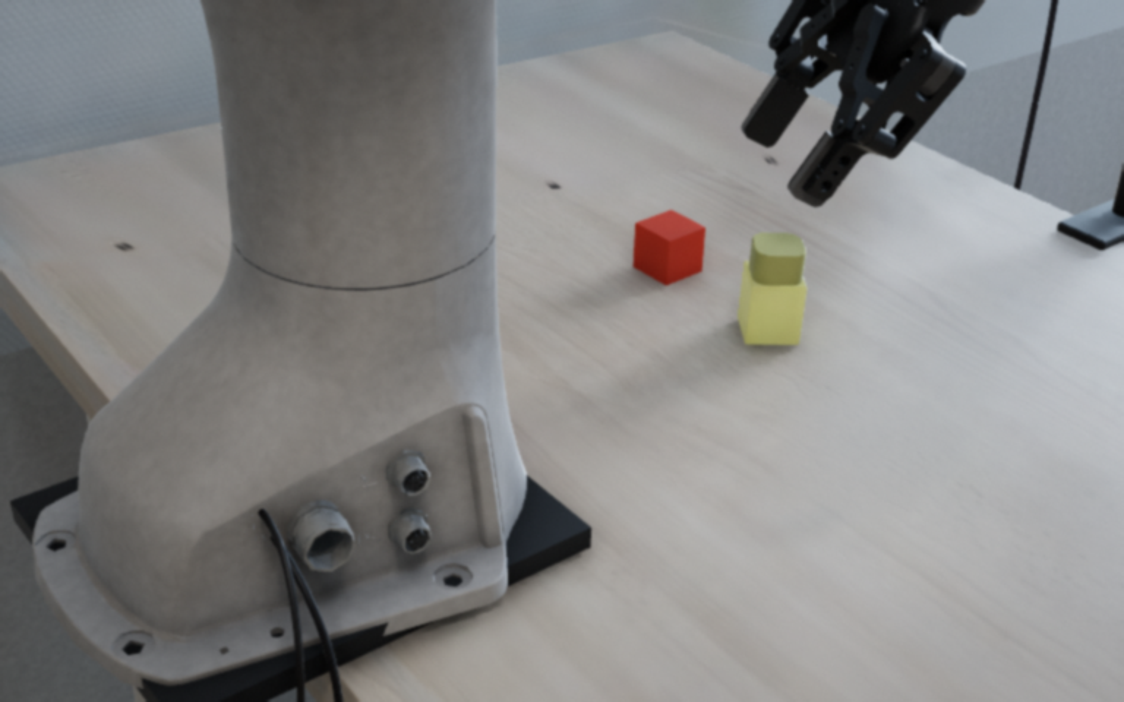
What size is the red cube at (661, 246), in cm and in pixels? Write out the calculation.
Actual size ≈ 4.2 cm
Edges: (633, 244), (703, 250)
Apparent size = √((703 - 633)² + (250 - 244)²) = 70 px
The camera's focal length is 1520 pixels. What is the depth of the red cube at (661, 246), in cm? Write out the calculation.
Distance from the camera = focal length × actual size / apparent size = 1520 × 4.2 / 70 = 91.2 cm
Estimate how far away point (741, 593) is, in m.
0.67
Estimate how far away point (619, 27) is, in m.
1.31
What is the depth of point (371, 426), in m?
0.61
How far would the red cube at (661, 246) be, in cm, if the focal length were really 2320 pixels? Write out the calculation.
Distance from the camera = focal length × actual size / apparent size = 2320 × 4.2 / 70 = 139.2 cm
